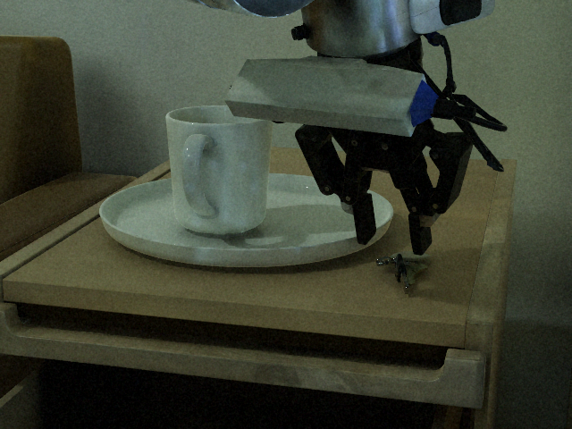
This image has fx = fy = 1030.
Prompt: what depth is the white mug @ column 205, row 152 at
Response: Estimated at 85.8 cm.

Prompt: Tell me the distance from the viewpoint to the point at column 565, row 172.
Response: 140.2 cm from the camera.

Prompt: Which of the point at column 434, row 247 and the point at column 205, row 374 is at the front, depth-wise?
Response: The nearer one is the point at column 205, row 374.

Prompt: What's the 3D distance the point at column 434, row 247 to the white mug @ column 205, row 152?
Response: 21.4 cm or so.

